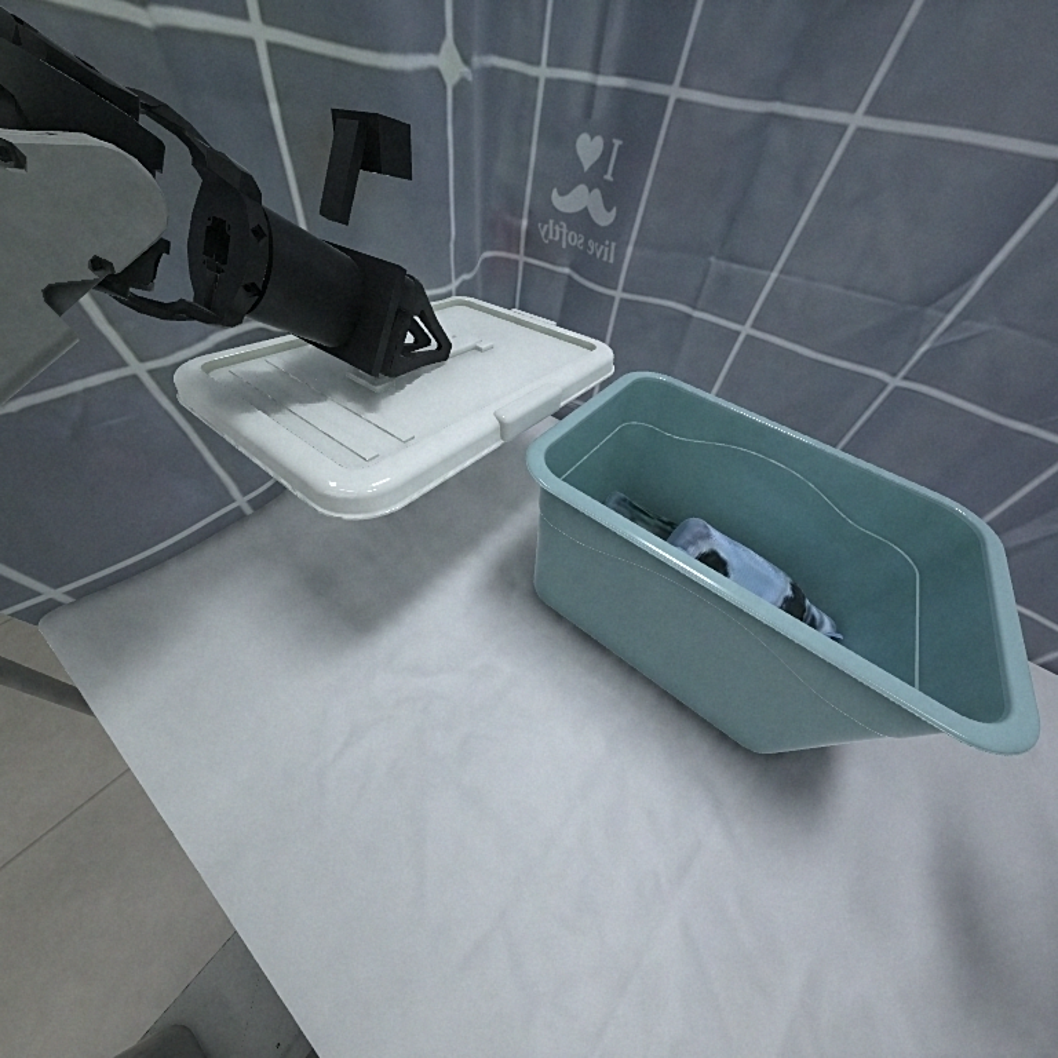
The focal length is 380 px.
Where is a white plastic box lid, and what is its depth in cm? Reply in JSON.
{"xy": [360, 458], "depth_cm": 23.1}
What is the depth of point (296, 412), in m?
0.26
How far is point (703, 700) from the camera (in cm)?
31.6
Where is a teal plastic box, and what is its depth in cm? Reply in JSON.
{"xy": [864, 526], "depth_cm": 33.8}
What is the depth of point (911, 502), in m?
0.31
